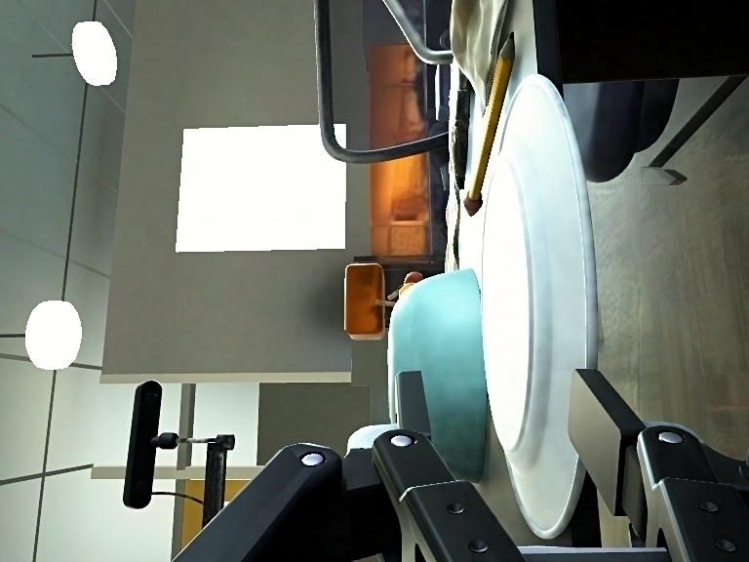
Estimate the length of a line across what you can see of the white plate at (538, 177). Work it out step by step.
True span ≈ 18.2 cm
Opposite edges: (539, 74), (539, 536)
Span in the image = 536 − 74 = 462 px
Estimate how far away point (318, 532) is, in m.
0.115
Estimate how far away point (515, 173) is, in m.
0.225
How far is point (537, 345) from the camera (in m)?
0.196
